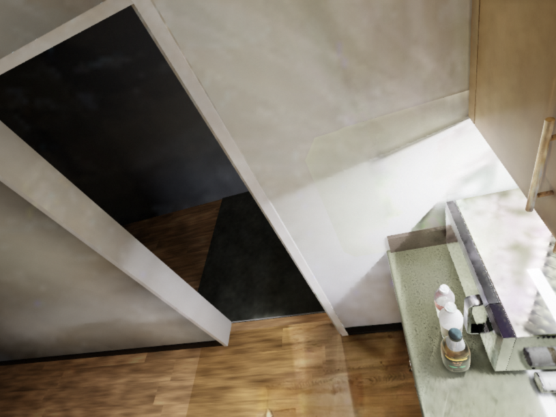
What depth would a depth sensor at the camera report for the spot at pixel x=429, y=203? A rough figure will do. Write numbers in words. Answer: One hundred fifteen centimetres
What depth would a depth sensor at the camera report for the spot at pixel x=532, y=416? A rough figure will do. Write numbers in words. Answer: Eighty-five centimetres
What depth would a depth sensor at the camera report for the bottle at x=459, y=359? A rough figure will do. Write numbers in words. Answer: Ninety-one centimetres
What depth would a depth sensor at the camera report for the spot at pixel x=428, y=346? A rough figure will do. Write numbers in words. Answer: One hundred six centimetres
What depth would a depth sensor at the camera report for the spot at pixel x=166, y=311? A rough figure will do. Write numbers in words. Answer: One hundred ninety-eight centimetres
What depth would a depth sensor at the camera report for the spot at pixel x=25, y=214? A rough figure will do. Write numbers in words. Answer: One hundred thirty-six centimetres
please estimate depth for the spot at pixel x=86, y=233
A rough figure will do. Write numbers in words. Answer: One hundred forty-six centimetres
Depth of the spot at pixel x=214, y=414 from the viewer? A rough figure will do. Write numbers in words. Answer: Two hundred four centimetres
